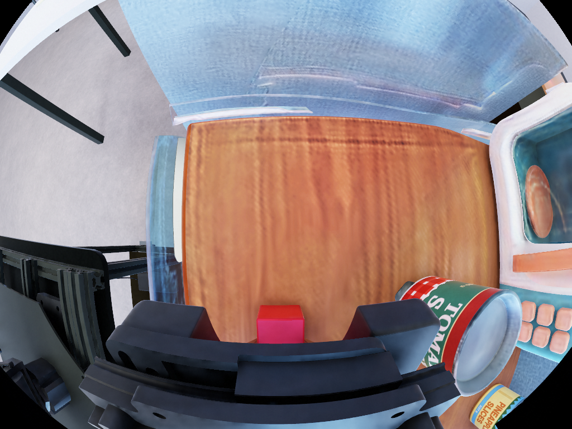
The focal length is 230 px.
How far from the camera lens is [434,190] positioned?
0.548ft

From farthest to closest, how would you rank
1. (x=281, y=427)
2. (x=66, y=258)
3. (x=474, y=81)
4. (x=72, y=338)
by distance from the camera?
(x=474, y=81) → (x=66, y=258) → (x=72, y=338) → (x=281, y=427)

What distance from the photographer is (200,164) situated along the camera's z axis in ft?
0.536

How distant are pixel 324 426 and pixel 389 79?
381 millimetres

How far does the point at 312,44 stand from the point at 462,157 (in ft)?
0.728

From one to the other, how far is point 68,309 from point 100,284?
47mm

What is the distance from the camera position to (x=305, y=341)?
0.125 metres

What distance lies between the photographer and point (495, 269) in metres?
0.162

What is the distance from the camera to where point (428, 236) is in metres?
0.163

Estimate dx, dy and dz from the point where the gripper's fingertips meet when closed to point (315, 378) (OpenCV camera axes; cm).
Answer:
(1.0, -6.2, -11.1)

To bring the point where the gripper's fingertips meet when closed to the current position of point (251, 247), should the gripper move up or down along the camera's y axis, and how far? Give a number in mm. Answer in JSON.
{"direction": "up", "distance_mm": 67}

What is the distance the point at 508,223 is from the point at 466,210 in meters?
0.052

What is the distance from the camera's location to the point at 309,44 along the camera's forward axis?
0.235m

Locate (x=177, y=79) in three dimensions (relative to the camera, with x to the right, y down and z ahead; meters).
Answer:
(-0.165, -0.206, 0.281)

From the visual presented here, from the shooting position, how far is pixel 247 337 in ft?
0.498

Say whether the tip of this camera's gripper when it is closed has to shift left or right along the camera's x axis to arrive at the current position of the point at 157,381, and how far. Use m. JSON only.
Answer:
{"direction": "left", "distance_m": 0.021}

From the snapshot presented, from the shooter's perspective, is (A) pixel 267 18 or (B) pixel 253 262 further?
(A) pixel 267 18

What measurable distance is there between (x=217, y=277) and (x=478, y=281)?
23.7cm

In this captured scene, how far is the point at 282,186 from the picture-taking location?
16.3 cm

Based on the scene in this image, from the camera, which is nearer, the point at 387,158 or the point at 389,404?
the point at 389,404

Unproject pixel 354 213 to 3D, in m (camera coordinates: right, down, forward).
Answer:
(0.050, -0.001, 0.163)

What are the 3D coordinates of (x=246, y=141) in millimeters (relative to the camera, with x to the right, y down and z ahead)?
(-30, -56, 166)

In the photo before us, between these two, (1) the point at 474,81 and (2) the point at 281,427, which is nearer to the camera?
(2) the point at 281,427

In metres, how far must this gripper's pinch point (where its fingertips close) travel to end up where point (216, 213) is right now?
0.103

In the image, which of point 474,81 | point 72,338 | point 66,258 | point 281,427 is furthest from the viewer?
point 474,81

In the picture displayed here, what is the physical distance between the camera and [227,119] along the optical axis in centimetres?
16.8

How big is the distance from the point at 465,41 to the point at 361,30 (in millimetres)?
149
